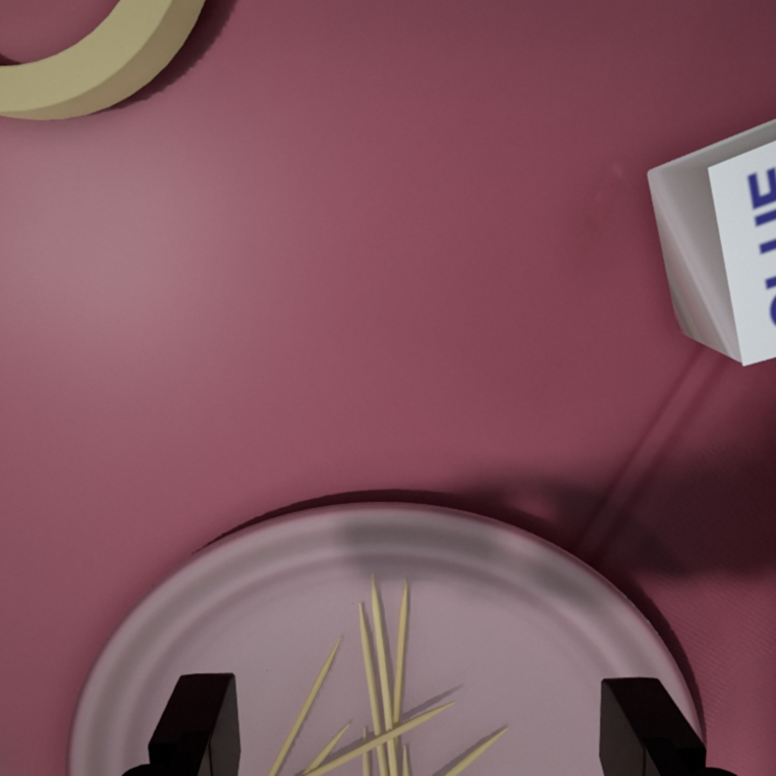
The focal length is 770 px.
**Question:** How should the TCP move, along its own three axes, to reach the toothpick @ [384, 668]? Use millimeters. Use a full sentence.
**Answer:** Go 4 millimeters to the left, 27 millimeters down and 57 millimeters forward.

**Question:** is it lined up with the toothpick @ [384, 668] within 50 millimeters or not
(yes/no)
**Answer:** Yes.

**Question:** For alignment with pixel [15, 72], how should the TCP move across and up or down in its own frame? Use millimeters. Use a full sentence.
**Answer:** The move is 72 millimeters to the left and 104 millimeters up.

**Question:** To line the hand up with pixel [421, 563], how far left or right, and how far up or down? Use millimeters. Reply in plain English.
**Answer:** Needs 4 millimeters to the right and 1 millimeter up to point at pixel [421, 563].

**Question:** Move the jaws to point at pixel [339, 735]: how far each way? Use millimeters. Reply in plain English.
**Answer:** 15 millimeters to the left and 47 millimeters down in the gripper frame.

